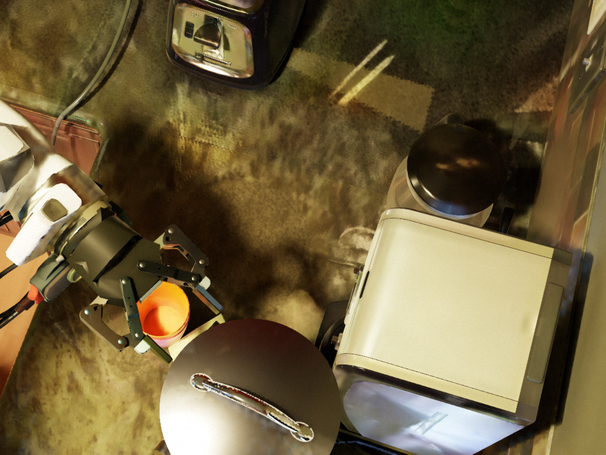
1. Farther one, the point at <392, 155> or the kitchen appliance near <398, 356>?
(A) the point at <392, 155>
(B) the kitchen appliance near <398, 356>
A
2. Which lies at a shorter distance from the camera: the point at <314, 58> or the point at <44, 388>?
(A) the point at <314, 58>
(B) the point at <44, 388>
B
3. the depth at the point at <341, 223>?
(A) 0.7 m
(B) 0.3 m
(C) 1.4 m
C
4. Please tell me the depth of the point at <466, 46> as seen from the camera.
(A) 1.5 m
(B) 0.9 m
A
